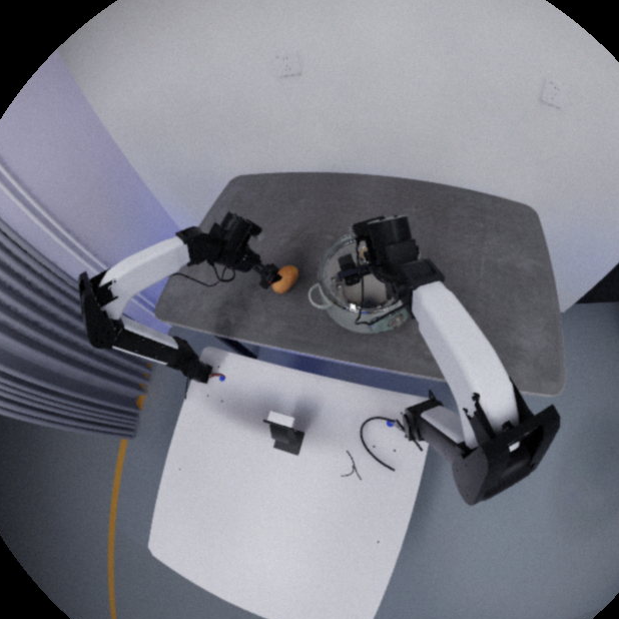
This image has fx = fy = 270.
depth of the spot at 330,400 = 63.1cm
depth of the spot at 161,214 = 154.4cm
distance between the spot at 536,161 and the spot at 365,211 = 69.7cm
